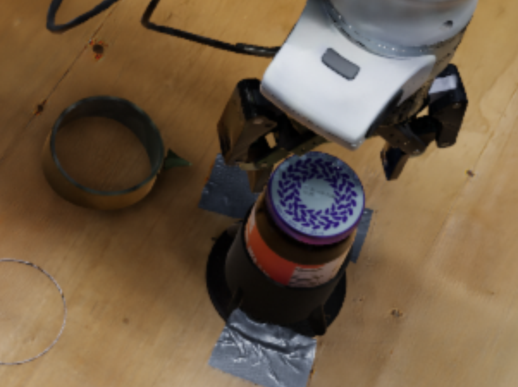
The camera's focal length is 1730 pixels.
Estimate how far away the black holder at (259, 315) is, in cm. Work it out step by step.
Actual size: about 10.3 cm
Opposite edges: (208, 257), (342, 307)
Size in the image = sqrt((342 - 208)^2 + (307 - 257)^2) = 143 px
Distance from the camera = focal length * actual size / size in the image = 1730 * 10.3 / 143 = 124.6 cm
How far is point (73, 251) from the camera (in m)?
1.232
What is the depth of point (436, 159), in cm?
134.2
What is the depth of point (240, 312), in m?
1.229
